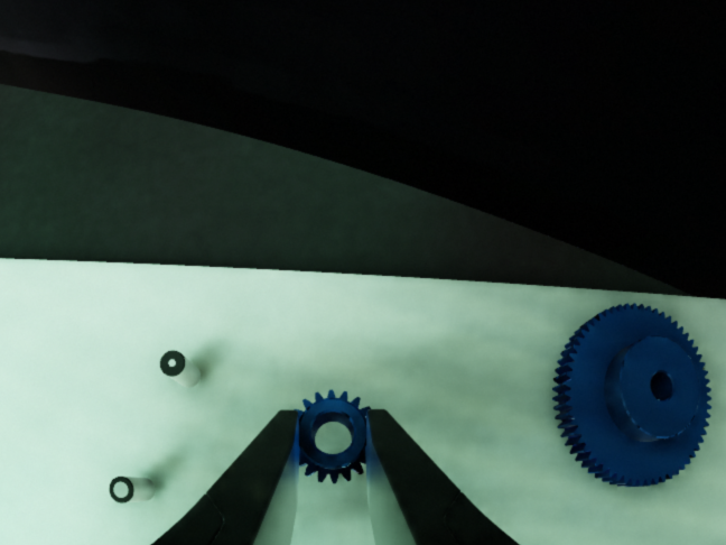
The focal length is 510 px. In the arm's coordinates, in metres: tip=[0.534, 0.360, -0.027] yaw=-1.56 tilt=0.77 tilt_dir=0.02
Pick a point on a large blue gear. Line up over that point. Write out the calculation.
Large blue gear: pixel (638, 416)
Spot straight below the gripper: (327, 442)
Error right in the picture ≈ 0.093 m
Error up in the picture ≈ 0.001 m
Picture right, in the arm's axes = (cos(yaw), sin(yaw)) = (cos(-1.56), sin(-1.56)) = (0.011, -1.000)
Picture up, in the arm's axes = (-sin(yaw), cos(yaw)) = (1.000, 0.011)
Move = error right · picture right + error up · picture up = 0.093 · (0.011, -1.000) + 0.001 · (1.000, 0.011) = (0.002, -0.093) m
New position = tip + move = (0.534, 0.360) + (0.002, -0.093) = (0.536, 0.267) m
Distance to move = √(0.002² + (-0.093)²) = 0.093 m
Lined up already (within 0.02 m)? 0.093 ≥ 0.02, so no
